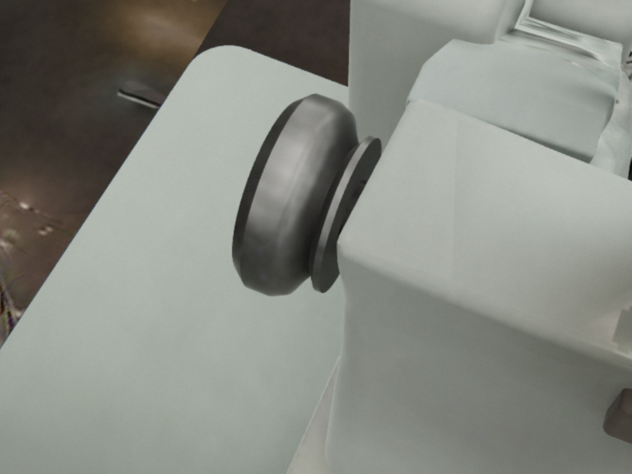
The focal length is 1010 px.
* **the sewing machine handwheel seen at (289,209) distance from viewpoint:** 15 inches.
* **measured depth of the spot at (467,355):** 15 inches.
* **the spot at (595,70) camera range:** 19 inches.
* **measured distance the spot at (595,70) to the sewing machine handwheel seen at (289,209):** 8 inches.
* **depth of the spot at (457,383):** 16 inches.
